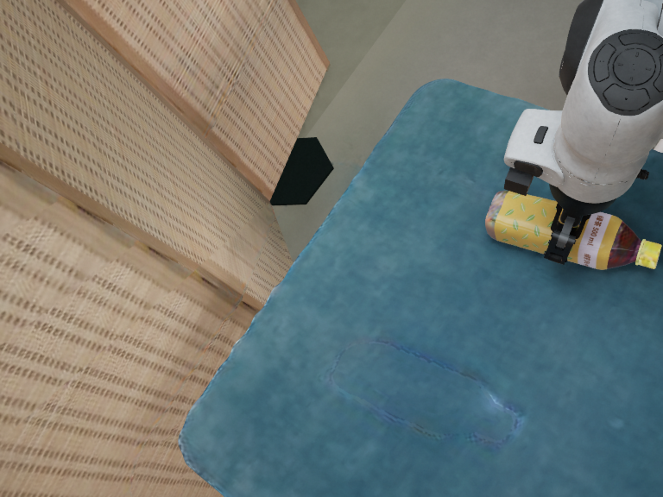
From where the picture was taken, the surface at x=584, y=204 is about 700 millimetres away.
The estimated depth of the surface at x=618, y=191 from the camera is 659 millimetres.
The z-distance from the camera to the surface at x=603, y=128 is 554 millimetres.
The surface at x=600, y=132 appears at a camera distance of 560 millimetres.
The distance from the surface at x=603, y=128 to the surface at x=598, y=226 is 283 millimetres.
